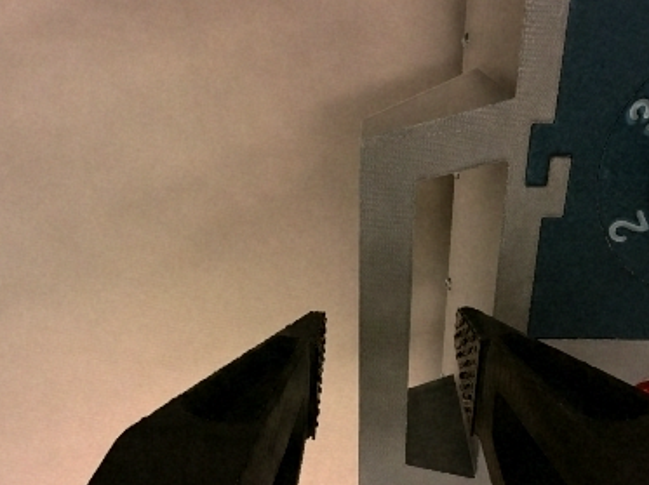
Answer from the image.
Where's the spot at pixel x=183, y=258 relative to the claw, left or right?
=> left
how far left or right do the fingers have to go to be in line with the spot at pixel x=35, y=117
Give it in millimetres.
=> left by 139 millimetres
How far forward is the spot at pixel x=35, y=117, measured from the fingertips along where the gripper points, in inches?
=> approximately 4 inches
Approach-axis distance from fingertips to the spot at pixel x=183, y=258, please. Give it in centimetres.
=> approximately 9 centimetres
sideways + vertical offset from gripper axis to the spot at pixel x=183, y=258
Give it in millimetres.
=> left by 87 millimetres and down by 29 millimetres
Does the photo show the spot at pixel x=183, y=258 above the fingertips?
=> yes
